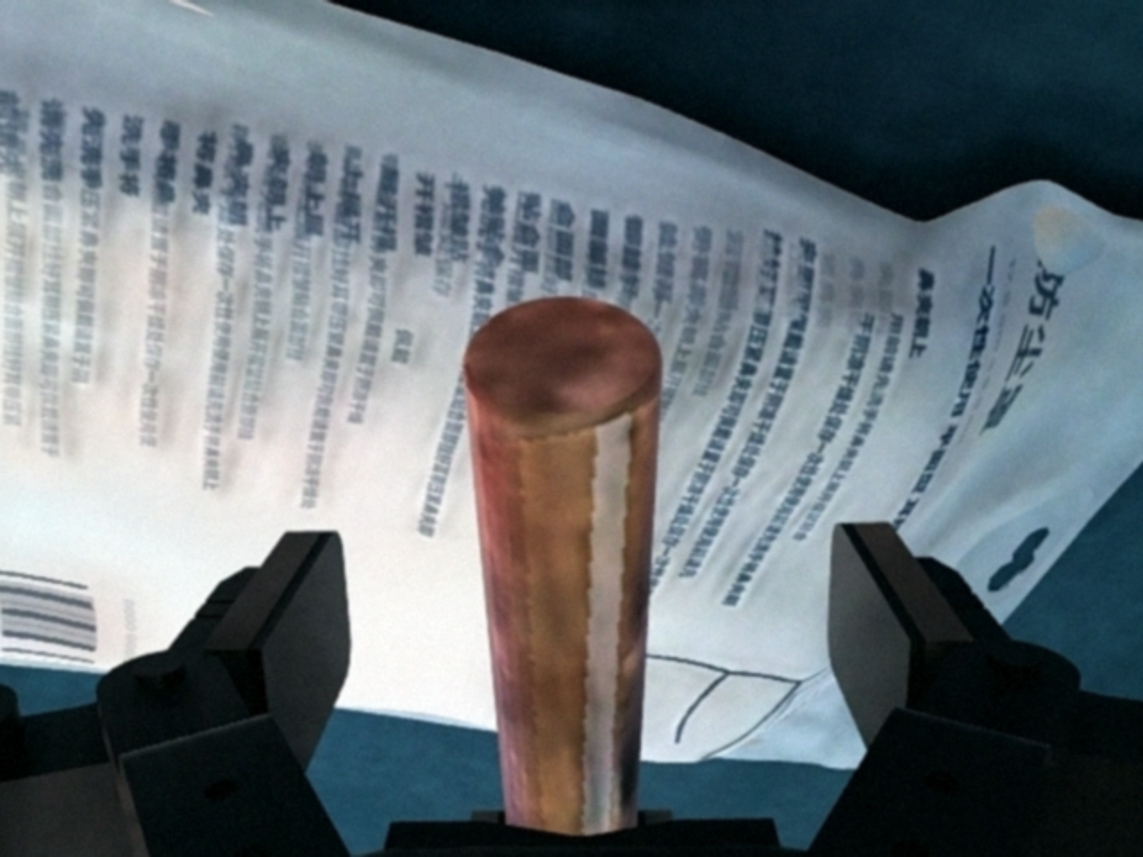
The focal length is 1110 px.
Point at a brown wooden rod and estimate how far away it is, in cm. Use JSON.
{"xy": [592, 506], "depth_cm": 13.3}
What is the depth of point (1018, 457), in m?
0.282
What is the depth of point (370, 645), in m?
0.294
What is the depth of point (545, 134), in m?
0.218
